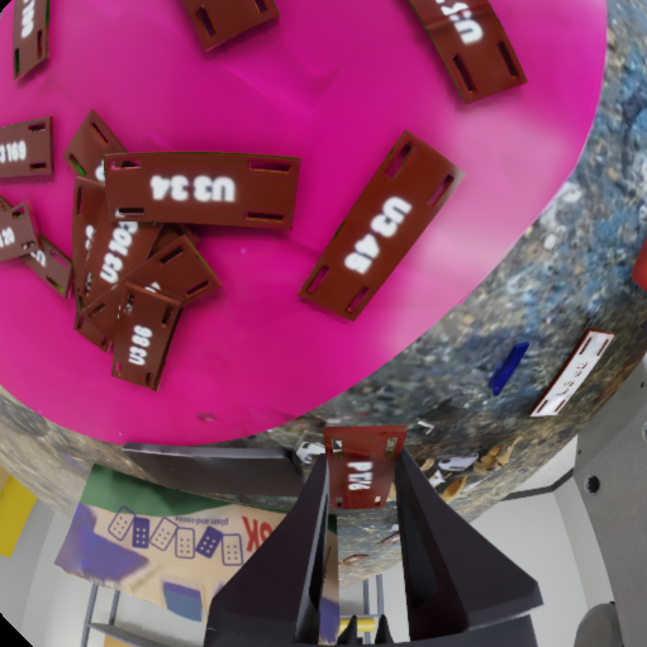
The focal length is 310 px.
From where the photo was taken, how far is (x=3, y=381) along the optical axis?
0.725ft

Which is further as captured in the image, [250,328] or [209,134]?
[250,328]

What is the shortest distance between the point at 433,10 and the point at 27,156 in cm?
18.9

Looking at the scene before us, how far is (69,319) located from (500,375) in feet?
0.89

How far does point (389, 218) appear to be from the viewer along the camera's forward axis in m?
0.11

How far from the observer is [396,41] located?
75 mm

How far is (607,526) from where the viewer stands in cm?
22.3

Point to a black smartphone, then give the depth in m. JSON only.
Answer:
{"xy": [252, 471], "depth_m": 0.230}

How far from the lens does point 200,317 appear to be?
0.492ft

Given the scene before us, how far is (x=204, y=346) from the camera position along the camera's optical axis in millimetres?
162

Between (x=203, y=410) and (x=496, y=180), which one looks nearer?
(x=496, y=180)

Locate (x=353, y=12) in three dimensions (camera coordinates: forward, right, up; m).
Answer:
(0.069, 0.008, 0.105)

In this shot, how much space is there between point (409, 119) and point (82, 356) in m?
0.24

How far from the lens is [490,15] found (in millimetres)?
60

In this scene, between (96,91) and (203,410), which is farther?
(203,410)

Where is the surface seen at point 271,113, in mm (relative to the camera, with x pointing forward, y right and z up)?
(94, -20, 74)

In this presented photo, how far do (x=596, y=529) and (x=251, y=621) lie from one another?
47.1 centimetres

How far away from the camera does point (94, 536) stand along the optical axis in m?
0.23
